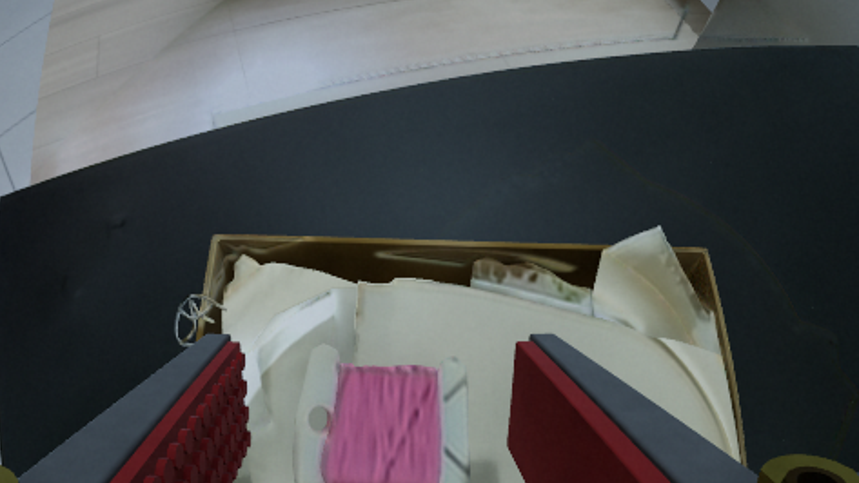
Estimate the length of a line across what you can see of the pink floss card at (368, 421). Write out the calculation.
Real size: about 4.2 cm
Edges: (296, 417), (468, 428)
Size in the image = sqrt((468 - 296)^2 + (428 - 417)^2) = 172 px
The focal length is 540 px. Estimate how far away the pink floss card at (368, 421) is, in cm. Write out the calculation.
Distance = focal length * real size / size in the image = 540 * 4.2 / 172 = 13.2 cm
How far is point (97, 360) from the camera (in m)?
0.189
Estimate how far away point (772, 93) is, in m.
0.259
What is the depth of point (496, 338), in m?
0.137
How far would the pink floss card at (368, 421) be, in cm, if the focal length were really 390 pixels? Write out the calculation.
Distance = focal length * real size / size in the image = 390 * 4.2 / 172 = 9.5 cm
